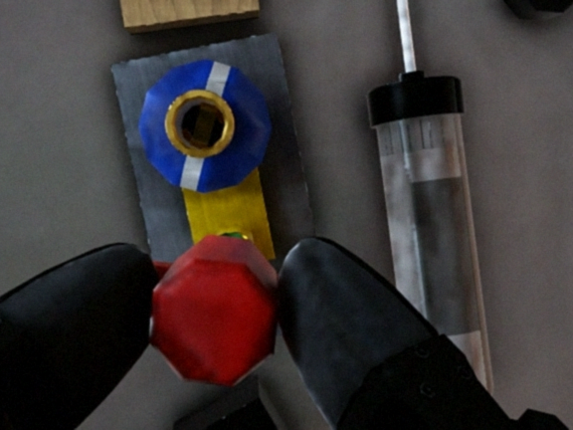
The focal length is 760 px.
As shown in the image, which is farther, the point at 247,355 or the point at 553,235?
the point at 553,235

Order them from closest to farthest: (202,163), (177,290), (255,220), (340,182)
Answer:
(177,290) → (202,163) → (255,220) → (340,182)

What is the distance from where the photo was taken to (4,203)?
333 millimetres

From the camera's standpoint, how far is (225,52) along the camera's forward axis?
0.314 meters

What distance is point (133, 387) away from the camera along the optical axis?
345 millimetres

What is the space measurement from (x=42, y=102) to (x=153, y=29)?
59 millimetres

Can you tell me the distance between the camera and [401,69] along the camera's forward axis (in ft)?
1.111

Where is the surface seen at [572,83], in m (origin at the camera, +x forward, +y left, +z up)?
(0.344, -0.128, 0.059)

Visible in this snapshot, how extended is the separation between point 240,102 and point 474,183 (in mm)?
132

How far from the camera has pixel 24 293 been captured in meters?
0.126

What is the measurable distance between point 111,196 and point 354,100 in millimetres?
116

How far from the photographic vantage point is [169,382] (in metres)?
0.345

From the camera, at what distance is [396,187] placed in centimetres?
31.0

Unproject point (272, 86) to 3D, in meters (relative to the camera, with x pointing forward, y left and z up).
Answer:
(0.317, 0.006, 0.054)

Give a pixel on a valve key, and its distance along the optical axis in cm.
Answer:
(217, 303), 13.0 cm

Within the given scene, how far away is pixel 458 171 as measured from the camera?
1.008ft

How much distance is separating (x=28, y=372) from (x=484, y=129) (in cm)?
26.8

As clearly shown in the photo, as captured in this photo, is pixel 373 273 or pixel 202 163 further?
pixel 202 163
